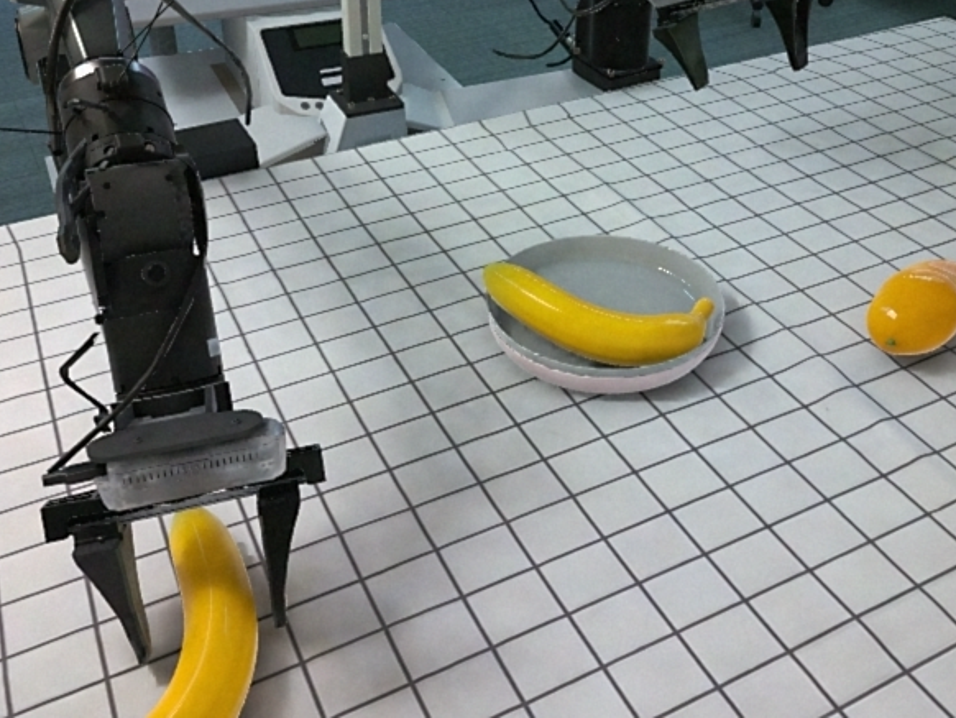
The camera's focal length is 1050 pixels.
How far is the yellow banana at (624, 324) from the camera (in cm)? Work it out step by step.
Actual size: about 15.7 cm
Edge pixels: (496, 302), (702, 338)
Size in pixels = sqrt((702 - 496)^2 + (338 - 302)^2) = 209 px
Distance from the camera = focal length * actual size / size in pixels = 1050 * 15.7 / 209 = 78.9 cm
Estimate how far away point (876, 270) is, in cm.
90.4
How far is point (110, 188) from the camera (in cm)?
53.9
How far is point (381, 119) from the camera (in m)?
1.20
